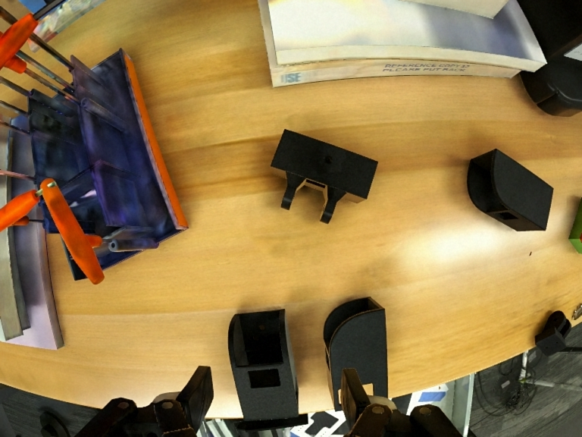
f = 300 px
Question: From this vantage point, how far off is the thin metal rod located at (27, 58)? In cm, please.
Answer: 12.5 cm

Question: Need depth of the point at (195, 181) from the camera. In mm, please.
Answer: 252 mm

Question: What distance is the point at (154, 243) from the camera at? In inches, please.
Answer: 9.3 in

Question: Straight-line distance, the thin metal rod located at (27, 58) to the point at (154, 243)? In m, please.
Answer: 0.182 m

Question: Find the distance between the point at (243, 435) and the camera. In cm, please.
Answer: 43.9 cm

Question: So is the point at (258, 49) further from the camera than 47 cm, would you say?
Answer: no

